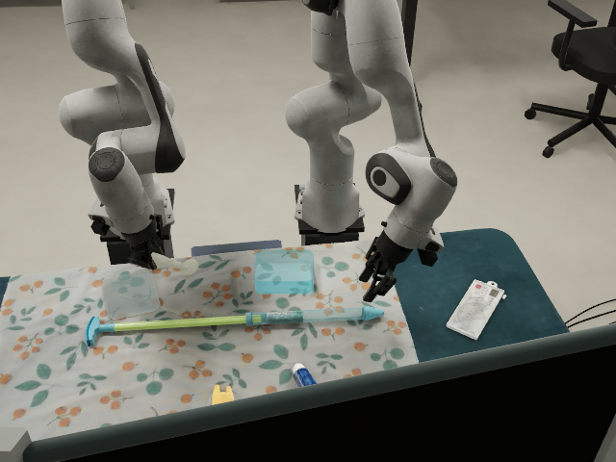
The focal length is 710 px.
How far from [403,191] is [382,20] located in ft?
1.059

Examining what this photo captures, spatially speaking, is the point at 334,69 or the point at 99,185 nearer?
the point at 99,185

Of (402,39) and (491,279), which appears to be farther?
(491,279)

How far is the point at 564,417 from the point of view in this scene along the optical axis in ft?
2.054

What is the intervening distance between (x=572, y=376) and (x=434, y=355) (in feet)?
3.148

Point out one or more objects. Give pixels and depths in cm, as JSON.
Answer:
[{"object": "flat white rectangular package", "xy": [467, 324], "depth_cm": 159.5}, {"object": "clear blue plastic box", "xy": [284, 274], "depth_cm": 172.7}, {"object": "beige toy hammer", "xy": [192, 268], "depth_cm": 160.0}, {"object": "blue green toy tube", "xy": [352, 313], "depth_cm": 159.3}]

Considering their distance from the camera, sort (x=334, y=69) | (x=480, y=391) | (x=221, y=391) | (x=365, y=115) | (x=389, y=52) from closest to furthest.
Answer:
(x=480, y=391) → (x=389, y=52) → (x=221, y=391) → (x=334, y=69) → (x=365, y=115)

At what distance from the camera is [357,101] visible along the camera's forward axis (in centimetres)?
165.3

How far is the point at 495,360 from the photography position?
0.539 meters

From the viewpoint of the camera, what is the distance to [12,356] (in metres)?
1.520

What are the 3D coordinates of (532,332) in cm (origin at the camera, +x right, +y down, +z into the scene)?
(50.5, 22.8, 159.0)

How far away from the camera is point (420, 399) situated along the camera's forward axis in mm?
552

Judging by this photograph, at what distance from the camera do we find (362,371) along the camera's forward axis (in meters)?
1.498

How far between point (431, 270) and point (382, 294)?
0.964ft

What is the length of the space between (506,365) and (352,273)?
3.907 ft

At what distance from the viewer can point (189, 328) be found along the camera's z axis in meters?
1.587

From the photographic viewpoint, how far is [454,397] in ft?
1.840

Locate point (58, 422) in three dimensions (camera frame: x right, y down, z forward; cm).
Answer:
(-48.1, 36.8, 139.4)
